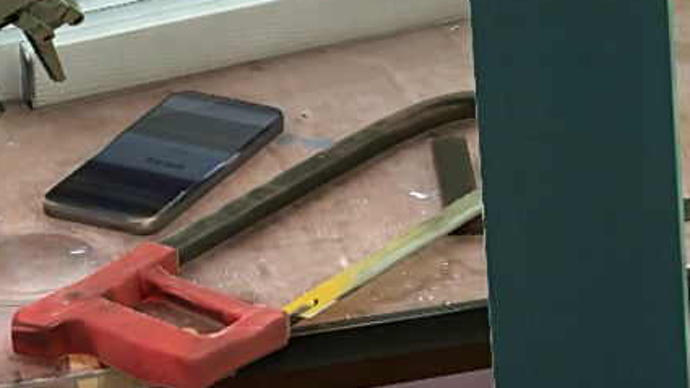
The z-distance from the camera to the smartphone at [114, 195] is 12 ft.
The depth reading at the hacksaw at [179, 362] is 12 ft.
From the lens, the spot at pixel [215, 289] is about 12 ft away.
